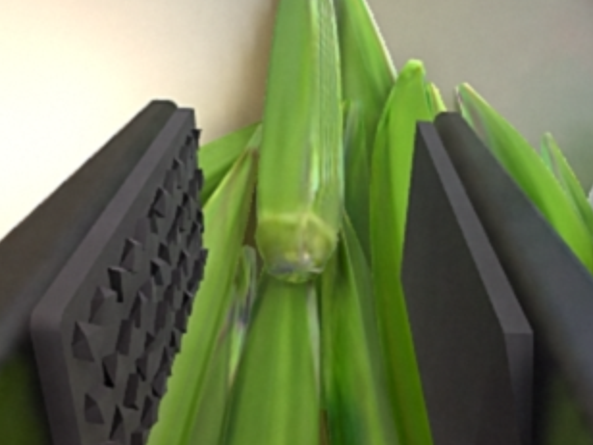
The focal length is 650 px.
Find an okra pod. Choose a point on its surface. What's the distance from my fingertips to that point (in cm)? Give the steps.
Where the fingertips would meet: at (304, 196), depth: about 9.2 cm
Okra pod: at (307, 158), depth: about 16.2 cm
Forward = object depth - fingertip depth = 16.2 - 9.2 = 7.0 cm
Right of the fingertips: about -0.3 cm
Down from the fingertips: about -1.6 cm
Straight-line distance = sqrt(forward^2 + right^2 + down^2) = sqrt(7.0^2 + (-0.3)^2 + (-1.6)^2) = 7.2 cm
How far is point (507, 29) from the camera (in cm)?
28.8
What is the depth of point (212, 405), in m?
0.153
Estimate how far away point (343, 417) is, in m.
0.148
